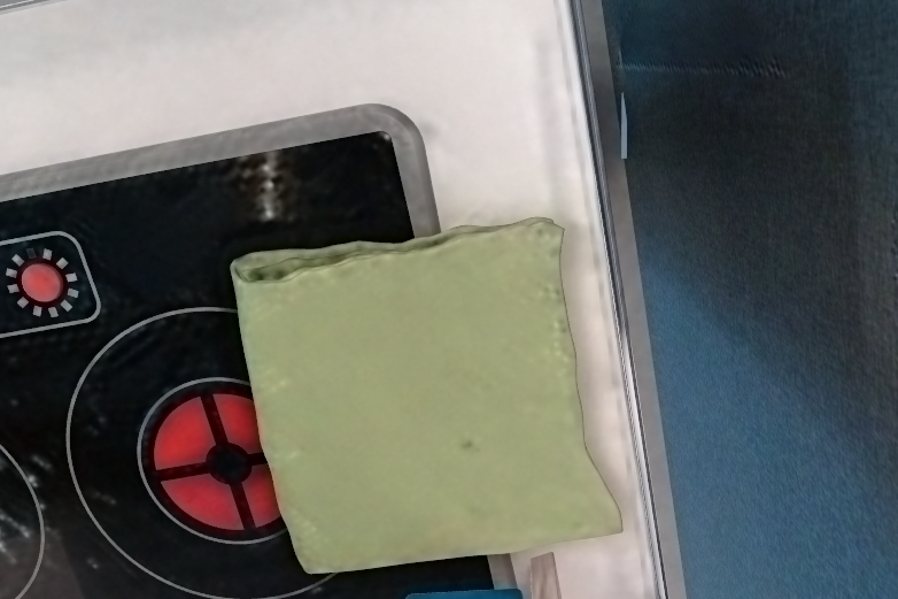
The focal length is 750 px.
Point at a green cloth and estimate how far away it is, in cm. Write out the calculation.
Pixel: (451, 422)
Endpoints: (257, 425), (576, 367)
Apparent size = √((576 - 257)² + (425 - 367)²) = 324 px
Real size ≈ 10.2 cm
Distance from the camera = focal length · real size / apparent size = 750 · 10.2 / 324 = 23.6 cm
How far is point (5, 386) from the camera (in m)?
0.242
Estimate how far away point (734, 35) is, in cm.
47.2
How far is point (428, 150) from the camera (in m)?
0.223
